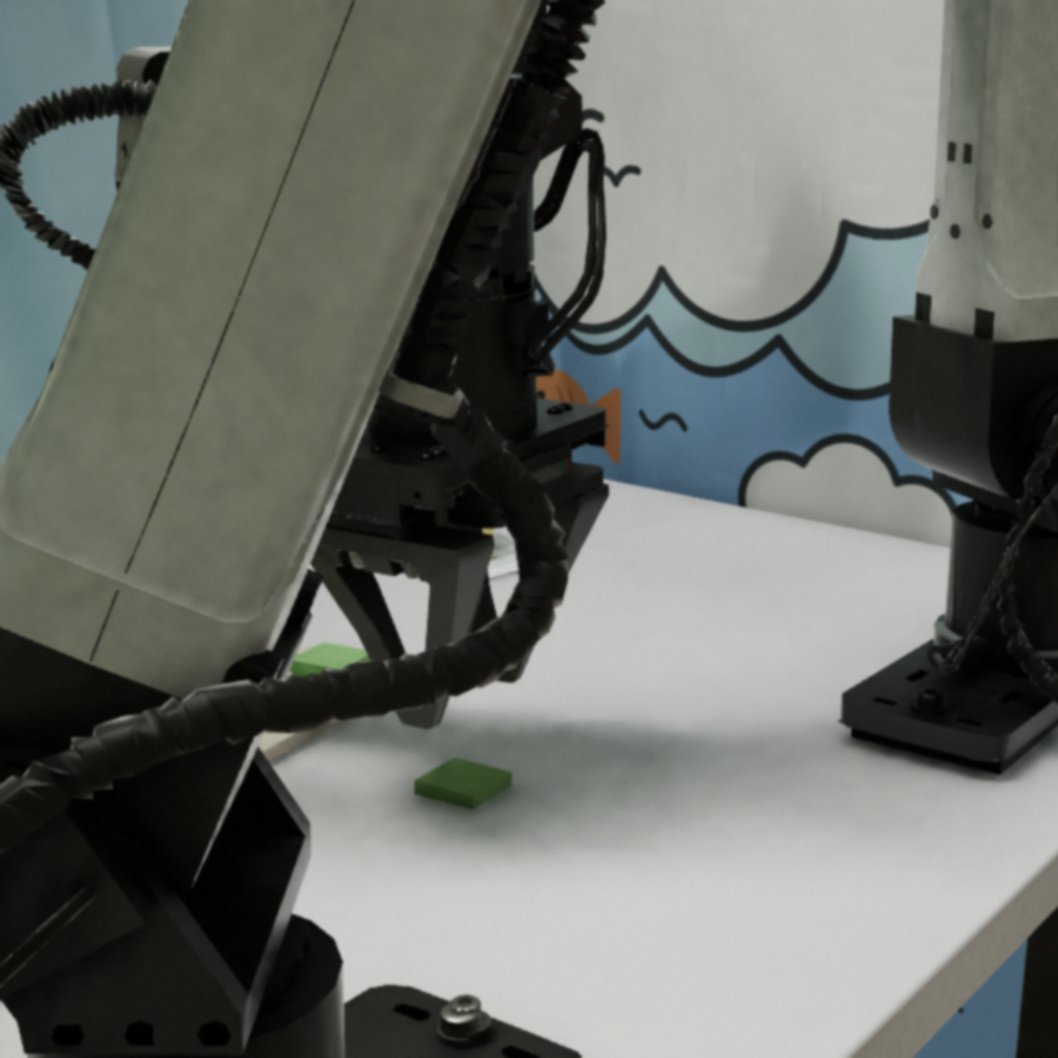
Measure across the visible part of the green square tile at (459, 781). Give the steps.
Physical size ≈ 2.7 cm
Opposite edges: (425, 773), (500, 792)
Size in the image = √((500 − 425)² + (792 − 773)²) = 77 px
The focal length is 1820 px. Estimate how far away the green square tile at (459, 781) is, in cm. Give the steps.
Distance = focal length × physical size ÷ size in the image = 1820 × 2.7 ÷ 77 = 63.8 cm
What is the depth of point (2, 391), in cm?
92.6
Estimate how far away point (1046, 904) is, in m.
0.617
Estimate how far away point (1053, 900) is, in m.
0.623
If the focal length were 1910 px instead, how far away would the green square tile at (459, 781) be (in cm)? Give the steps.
Distance = focal length × physical size ÷ size in the image = 1910 × 2.7 ÷ 77 = 67.0 cm
